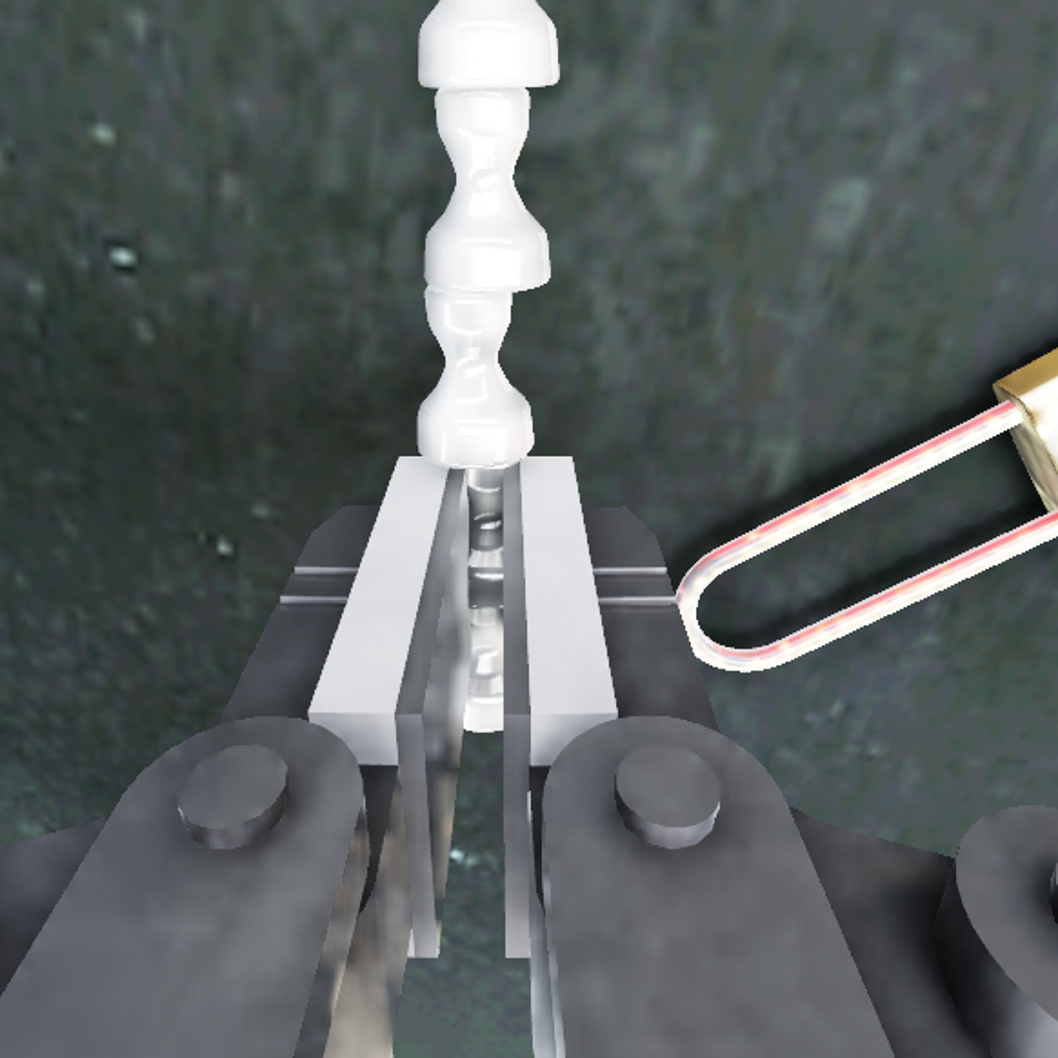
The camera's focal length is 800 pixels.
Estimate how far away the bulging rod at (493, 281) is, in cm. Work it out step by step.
Physical span ≈ 1.0 cm
Endpoints: (425, 281), (547, 281)
Span in the image = 547 − 425 = 122 px
Distance = focal length × physical span / span in the image = 800 × 1.0 / 122 = 6.6 cm
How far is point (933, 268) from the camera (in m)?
0.13
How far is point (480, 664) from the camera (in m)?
0.08
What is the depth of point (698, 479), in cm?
14.7
